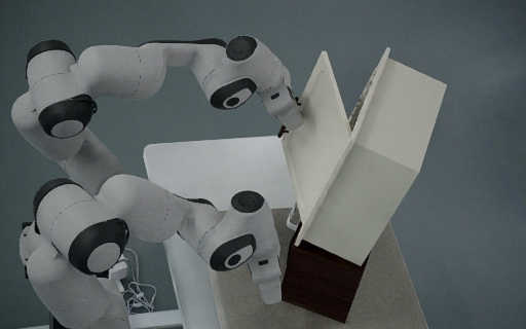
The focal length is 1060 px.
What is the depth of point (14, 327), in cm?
355.3
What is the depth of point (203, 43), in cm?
242.2
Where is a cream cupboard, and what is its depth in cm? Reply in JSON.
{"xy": [363, 160], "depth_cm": 229.0}
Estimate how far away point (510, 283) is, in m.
4.03
